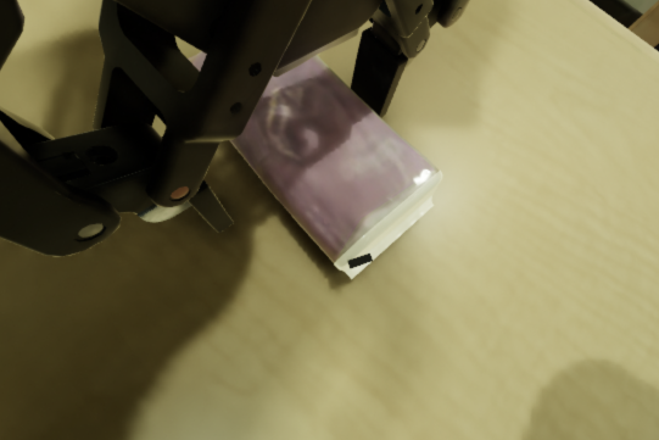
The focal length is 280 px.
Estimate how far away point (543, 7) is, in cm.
21.1
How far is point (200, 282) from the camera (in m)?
0.110
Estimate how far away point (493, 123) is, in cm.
16.6
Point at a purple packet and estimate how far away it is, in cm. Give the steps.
Position in the image: (306, 165)
Edge pixels: (282, 204), (379, 117)
Size in pixels = sqrt((379 - 282)**2 + (204 - 117)**2) = 130 px
Actual size ~ 5.7 cm
Distance = focal length * actual size / size in pixels = 280 * 5.7 / 130 = 12.3 cm
